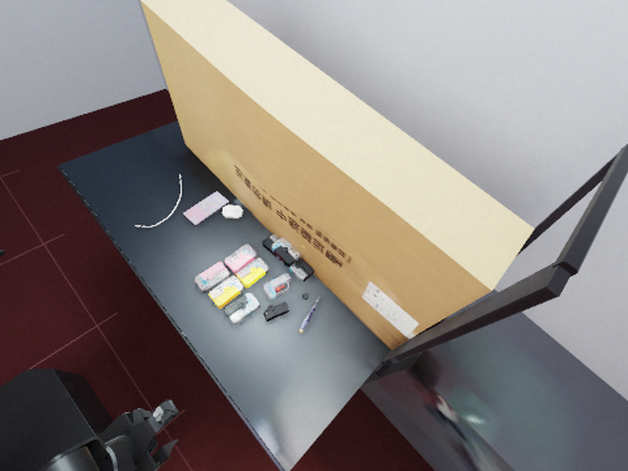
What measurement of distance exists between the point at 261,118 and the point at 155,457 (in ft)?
2.149

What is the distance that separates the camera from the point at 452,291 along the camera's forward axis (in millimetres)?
531

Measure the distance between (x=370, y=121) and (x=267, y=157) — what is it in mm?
264

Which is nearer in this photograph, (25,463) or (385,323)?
(385,323)

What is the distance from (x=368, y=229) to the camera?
0.612 metres

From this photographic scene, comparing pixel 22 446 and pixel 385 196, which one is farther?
pixel 22 446

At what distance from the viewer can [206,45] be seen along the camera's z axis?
2.376ft

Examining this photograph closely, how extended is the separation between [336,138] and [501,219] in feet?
1.201

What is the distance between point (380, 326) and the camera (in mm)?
831

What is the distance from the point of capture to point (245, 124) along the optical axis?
28.61 inches

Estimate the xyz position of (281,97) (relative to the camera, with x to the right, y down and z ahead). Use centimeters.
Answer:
(-6.6, -30.7, 65.6)

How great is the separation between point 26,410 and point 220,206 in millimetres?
1001

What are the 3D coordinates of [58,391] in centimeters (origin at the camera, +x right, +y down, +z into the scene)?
(-93.4, 57.7, 114.9)

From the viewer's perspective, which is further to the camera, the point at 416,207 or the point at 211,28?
the point at 211,28

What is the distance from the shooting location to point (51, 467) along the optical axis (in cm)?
38.5

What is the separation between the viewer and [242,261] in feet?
3.076

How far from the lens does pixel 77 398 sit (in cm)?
117.7
